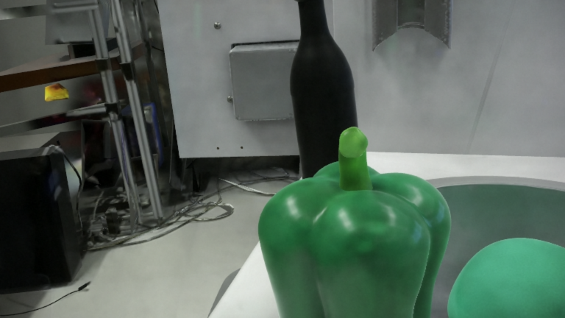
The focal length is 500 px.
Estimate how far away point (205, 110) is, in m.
0.613
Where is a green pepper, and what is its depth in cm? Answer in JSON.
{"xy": [365, 247], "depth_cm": 11.3}
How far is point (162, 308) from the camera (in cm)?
167.0
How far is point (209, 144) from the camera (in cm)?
62.8
